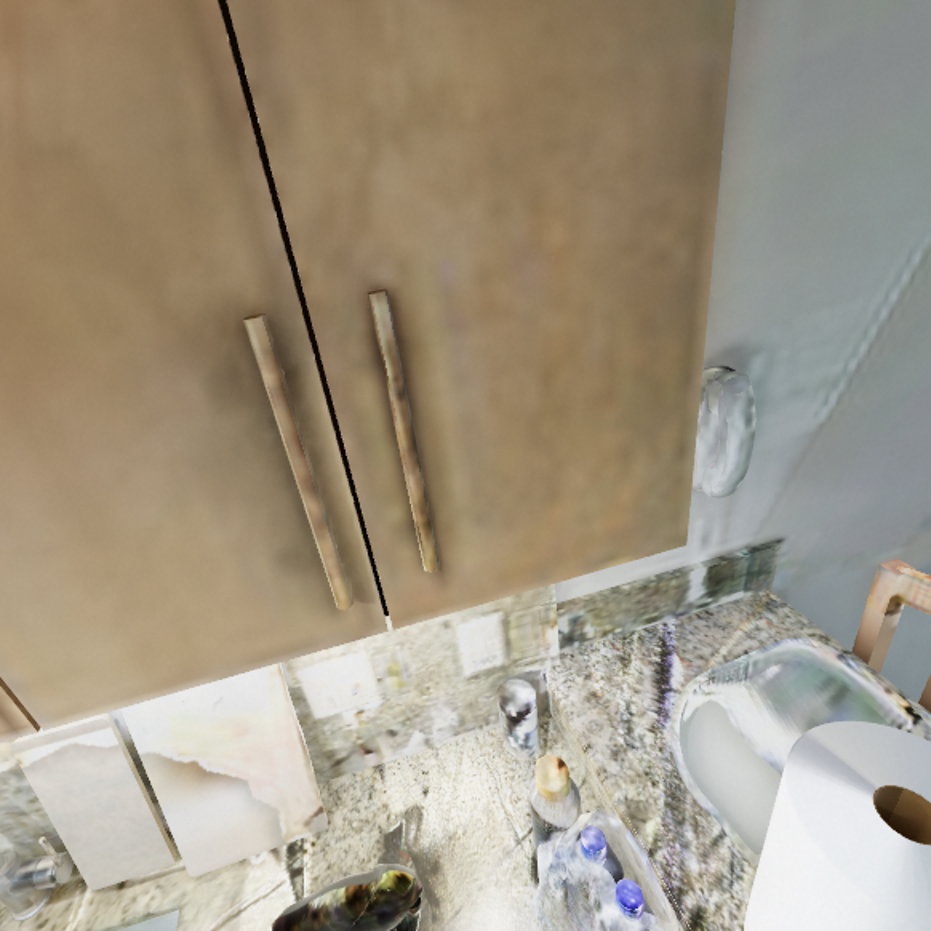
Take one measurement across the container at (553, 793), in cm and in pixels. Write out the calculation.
True size ≈ 9.8 cm
Edges: (548, 755), (559, 835)
Apparent size = √((559 − 548)² + (835 − 755)²) = 81 px
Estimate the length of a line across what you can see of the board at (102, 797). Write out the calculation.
True size ≈ 14.2 cm
Edges: (51, 822), (140, 780)
Apparent size = √((140 − 51)² + (822 − 780)²) = 98 px
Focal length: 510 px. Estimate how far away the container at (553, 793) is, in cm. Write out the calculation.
Distance = focal length × true size / apparent size = 510 × 9.8 / 81 = 61.7 cm
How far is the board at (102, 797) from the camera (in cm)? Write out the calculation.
Distance = focal length × true size / apparent size = 510 × 14.2 / 98 = 73.9 cm
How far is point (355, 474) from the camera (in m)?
0.345
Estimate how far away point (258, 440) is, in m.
0.321
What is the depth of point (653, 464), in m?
0.394
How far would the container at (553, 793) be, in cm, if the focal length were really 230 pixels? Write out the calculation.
Distance = focal length × true size / apparent size = 230 × 9.8 / 81 = 27.8 cm
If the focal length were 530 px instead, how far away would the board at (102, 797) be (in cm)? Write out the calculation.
Distance = focal length × true size / apparent size = 530 × 14.2 / 98 = 76.8 cm
